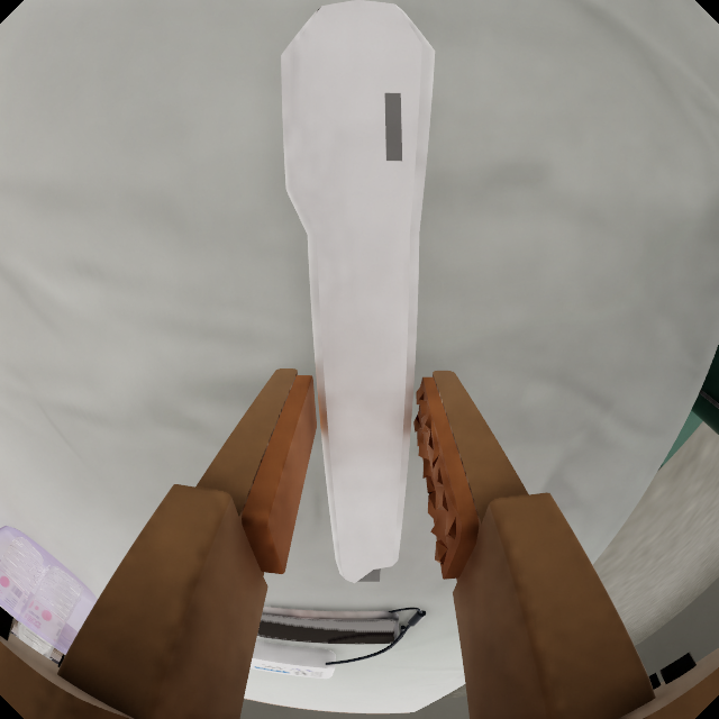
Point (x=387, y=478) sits 6.6cm from the camera.
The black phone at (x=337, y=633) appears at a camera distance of 24.9cm.
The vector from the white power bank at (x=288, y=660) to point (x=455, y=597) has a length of 41.4cm.
